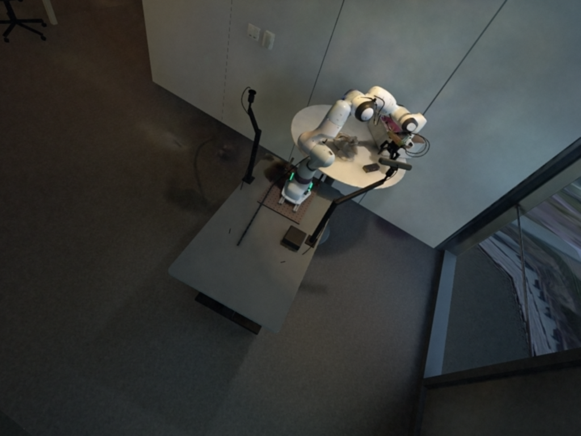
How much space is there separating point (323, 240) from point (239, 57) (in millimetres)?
2044

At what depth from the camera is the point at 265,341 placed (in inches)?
84.11

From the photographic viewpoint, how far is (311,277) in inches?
100.93

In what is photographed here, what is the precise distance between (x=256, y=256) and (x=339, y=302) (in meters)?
1.27

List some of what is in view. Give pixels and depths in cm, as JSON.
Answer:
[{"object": "crumpled towel", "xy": [344, 143], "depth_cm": 197.2}]

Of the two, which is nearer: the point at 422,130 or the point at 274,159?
the point at 274,159

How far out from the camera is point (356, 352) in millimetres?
2270

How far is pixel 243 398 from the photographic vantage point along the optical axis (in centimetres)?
188.9

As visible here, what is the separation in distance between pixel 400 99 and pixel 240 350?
94.29 inches

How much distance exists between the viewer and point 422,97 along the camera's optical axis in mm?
2269

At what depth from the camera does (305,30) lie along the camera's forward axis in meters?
2.36

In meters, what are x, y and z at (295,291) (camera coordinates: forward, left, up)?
(1.476, -0.029, -0.391)

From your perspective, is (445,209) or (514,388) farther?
(445,209)

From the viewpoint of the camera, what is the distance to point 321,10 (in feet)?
7.26

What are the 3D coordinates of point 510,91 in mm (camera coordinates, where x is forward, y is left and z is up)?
(1981, -1571, 906)

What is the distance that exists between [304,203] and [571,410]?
162.2 cm

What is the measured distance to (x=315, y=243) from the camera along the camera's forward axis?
1671 millimetres

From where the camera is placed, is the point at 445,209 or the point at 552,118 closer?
the point at 552,118
